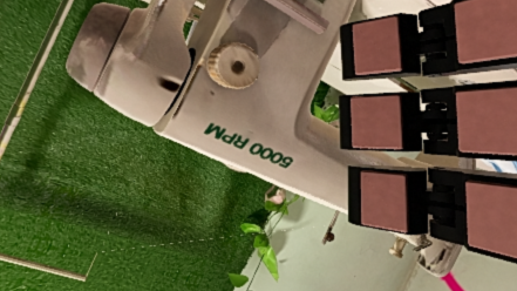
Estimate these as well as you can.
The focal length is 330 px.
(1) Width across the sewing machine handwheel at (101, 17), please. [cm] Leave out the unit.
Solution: 3.1
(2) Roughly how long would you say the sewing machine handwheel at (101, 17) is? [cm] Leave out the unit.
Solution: 7.4
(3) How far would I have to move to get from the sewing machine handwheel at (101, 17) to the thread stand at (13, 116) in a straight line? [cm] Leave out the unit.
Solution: 36.6
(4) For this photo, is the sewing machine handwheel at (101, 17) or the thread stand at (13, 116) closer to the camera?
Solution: sewing machine handwheel
